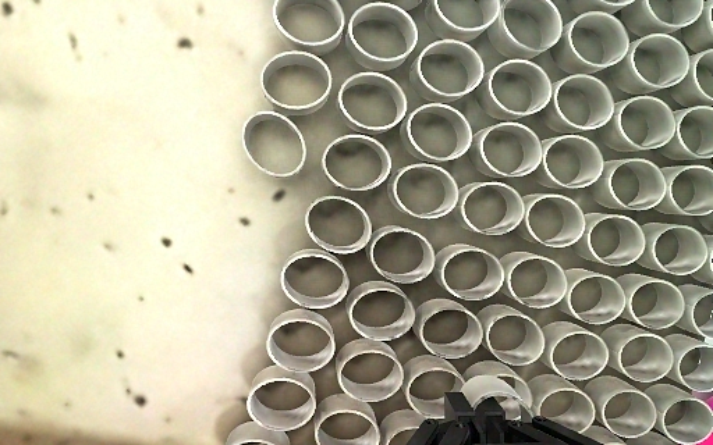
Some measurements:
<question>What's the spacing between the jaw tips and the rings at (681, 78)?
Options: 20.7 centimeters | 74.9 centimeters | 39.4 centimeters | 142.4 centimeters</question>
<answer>20.7 centimeters</answer>
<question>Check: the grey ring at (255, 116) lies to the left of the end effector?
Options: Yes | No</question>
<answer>Yes</answer>
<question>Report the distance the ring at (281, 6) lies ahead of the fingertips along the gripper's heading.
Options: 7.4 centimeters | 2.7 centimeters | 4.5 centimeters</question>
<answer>2.7 centimeters</answer>
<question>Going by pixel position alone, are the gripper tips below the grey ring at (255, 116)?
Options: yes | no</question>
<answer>yes</answer>
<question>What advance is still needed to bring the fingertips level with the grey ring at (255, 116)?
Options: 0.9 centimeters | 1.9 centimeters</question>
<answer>1.9 centimeters</answer>
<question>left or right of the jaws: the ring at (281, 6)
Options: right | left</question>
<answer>left</answer>
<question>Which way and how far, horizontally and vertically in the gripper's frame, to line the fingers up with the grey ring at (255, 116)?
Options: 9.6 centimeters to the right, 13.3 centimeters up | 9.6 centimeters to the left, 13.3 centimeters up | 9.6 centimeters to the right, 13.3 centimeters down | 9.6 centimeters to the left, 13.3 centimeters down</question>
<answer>9.6 centimeters to the left, 13.3 centimeters up</answer>
